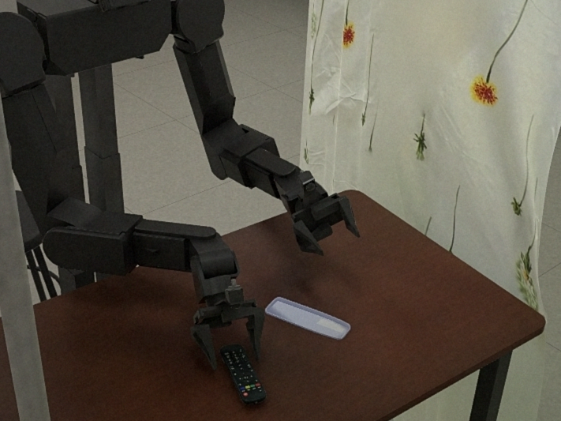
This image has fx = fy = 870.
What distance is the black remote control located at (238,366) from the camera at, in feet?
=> about 4.8 ft
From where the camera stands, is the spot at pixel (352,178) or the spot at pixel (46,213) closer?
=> the spot at pixel (46,213)
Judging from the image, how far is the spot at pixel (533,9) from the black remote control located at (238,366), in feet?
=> about 2.7 ft
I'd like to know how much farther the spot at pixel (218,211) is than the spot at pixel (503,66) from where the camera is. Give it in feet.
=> about 5.7 ft
